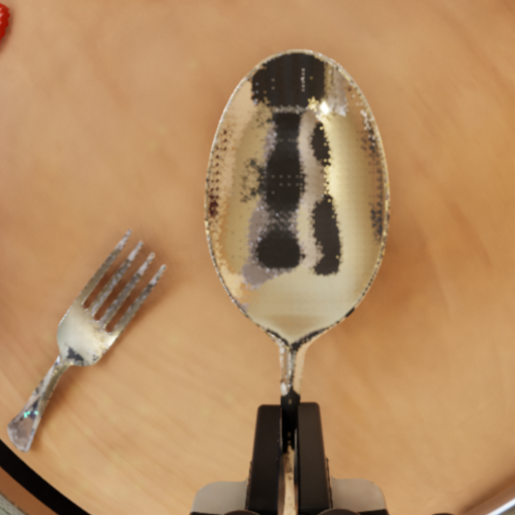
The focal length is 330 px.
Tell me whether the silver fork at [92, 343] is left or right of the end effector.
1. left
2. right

1

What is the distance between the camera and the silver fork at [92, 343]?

5in

